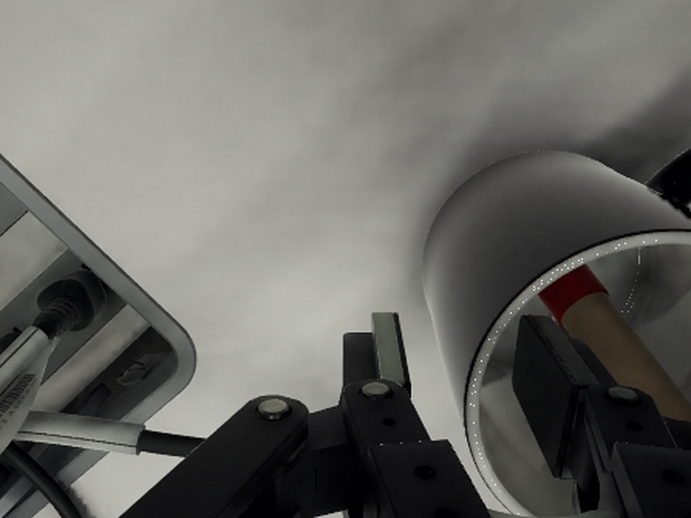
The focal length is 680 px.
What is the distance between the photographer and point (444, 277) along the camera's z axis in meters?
0.19

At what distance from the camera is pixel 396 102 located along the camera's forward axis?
224 millimetres

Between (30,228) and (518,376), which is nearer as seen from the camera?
(518,376)

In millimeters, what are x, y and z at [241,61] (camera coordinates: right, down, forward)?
(-33, -64, 220)

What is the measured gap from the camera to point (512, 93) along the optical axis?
223 millimetres

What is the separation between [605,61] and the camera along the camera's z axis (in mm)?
219

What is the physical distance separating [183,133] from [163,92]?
15 mm

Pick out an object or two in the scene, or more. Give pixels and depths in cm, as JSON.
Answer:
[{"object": "plug", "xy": [65, 299], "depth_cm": 26.5}]

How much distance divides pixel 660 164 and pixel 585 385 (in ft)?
0.42

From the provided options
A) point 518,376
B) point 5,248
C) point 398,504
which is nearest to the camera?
point 398,504

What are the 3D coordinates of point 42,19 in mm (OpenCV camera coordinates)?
(-96, -76, 216)

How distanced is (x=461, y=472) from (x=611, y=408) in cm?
4.1

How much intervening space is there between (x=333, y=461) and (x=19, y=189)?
0.17m

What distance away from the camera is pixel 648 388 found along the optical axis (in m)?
0.17

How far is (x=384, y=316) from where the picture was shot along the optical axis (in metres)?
0.16

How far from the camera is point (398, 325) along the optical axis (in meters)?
0.16

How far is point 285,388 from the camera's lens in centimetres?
25.8

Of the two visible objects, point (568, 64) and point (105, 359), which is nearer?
point (568, 64)
